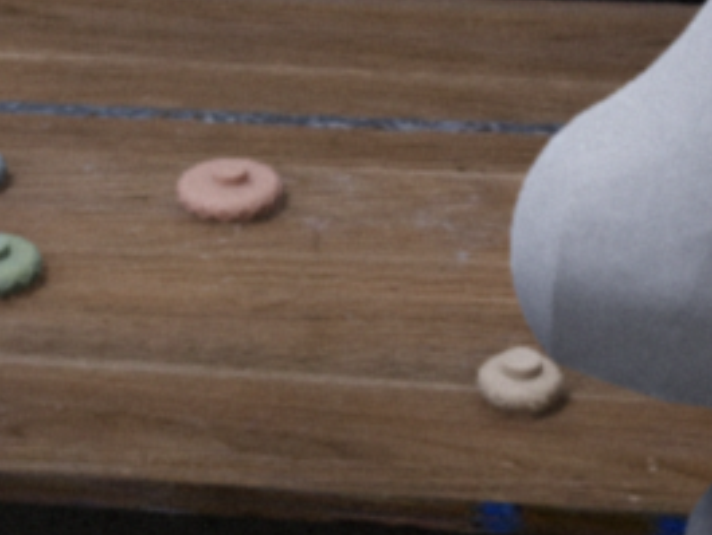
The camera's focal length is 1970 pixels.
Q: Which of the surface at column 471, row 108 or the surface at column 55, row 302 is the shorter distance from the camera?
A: the surface at column 55, row 302
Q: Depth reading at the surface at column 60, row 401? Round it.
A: around 1.2 m
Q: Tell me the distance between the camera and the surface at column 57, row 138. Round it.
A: around 1.5 m
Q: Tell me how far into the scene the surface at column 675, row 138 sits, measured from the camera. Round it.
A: around 0.7 m
